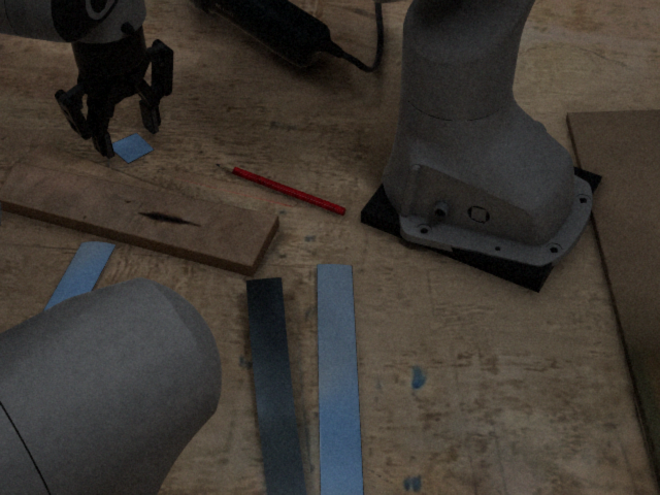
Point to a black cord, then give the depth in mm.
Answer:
[380,24], 1440 mm

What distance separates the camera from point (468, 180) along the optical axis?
113.8 cm

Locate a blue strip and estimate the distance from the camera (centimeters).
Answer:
[339, 345], 111.5 centimeters

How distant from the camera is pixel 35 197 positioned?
1.24 metres

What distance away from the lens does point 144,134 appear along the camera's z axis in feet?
4.35

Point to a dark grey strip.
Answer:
(260, 309)

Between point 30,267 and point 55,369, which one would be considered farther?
point 30,267

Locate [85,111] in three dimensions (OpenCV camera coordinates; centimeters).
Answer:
(-28.7, -15.9, 135.4)

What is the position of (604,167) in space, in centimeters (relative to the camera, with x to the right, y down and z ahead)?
(30.0, -8.7, 126.0)

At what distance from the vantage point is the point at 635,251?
117.8cm

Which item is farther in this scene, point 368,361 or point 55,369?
point 368,361

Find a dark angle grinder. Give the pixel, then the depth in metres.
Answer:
(284, 29), 1.369 metres

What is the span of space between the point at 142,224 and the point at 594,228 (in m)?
0.47

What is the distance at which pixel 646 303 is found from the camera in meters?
1.13

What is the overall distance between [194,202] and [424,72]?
11.77 inches

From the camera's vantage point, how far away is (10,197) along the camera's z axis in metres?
1.24

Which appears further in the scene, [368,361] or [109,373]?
[368,361]

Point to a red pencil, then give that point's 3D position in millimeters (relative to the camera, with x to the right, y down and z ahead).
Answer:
(242, 172), at (-96, -82, 1269)

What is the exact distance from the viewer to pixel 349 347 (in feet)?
3.66

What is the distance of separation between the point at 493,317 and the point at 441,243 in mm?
95

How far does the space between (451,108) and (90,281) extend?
1.322ft

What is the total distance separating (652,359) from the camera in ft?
3.57

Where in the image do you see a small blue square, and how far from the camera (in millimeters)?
[124,147], 1308 millimeters
